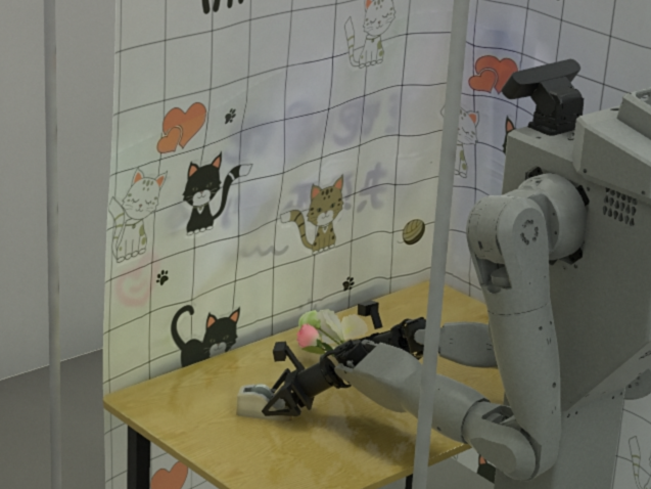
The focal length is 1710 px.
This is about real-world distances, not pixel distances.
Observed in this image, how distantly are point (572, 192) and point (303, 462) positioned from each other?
0.77 meters

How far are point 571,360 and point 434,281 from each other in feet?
2.38

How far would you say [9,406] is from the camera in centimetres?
497.3

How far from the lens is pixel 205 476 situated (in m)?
3.30

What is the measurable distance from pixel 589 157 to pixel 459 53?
647 mm

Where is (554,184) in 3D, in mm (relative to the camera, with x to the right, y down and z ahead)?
(409, -107, 3065)

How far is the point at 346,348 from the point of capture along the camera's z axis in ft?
11.23

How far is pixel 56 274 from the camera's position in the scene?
3.43 metres

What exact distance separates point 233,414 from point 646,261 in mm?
968

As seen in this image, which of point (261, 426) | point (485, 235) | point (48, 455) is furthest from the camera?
point (48, 455)

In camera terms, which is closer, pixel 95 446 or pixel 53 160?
pixel 53 160

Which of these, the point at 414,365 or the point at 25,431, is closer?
the point at 414,365

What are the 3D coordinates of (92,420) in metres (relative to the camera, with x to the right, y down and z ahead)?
(-0.670, 0.507, 4.923)

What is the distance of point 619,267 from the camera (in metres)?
3.03

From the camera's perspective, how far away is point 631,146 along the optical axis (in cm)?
291.2

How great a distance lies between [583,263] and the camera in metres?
3.10

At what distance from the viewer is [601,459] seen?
336.4cm

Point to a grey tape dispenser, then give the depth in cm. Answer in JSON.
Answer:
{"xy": [250, 401], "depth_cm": 348.6}
